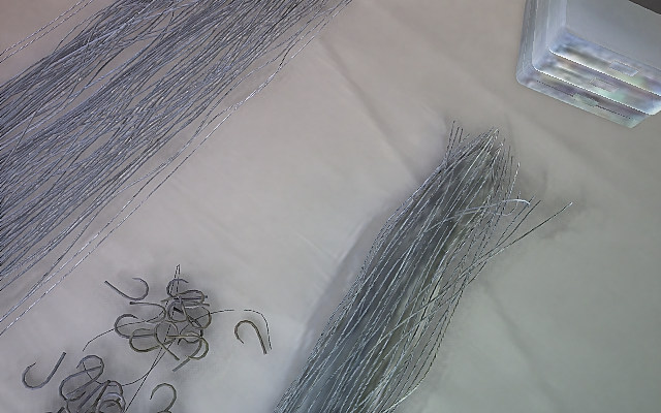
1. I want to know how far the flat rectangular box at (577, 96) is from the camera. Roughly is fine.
Approx. 30 cm
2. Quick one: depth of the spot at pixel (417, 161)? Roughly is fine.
Approx. 28 cm
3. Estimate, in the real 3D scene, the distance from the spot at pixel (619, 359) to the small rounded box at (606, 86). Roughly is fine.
Approx. 14 cm
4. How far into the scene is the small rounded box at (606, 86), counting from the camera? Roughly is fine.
Approx. 29 cm
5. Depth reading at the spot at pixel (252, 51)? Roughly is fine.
Approx. 27 cm
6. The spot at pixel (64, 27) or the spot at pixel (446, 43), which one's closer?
The spot at pixel (64, 27)
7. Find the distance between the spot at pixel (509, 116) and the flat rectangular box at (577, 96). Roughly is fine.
Approx. 4 cm
